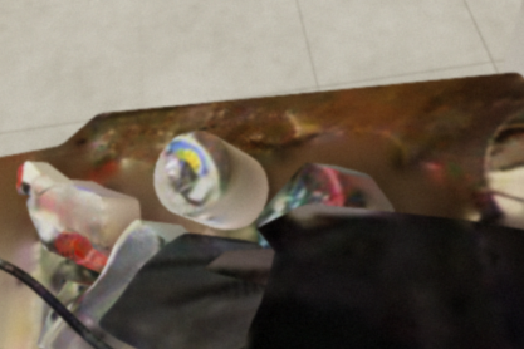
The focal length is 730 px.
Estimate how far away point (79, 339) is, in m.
0.470
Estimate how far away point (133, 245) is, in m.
0.512
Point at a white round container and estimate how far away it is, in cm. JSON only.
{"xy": [220, 198], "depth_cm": 51.1}
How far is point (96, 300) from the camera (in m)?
0.487
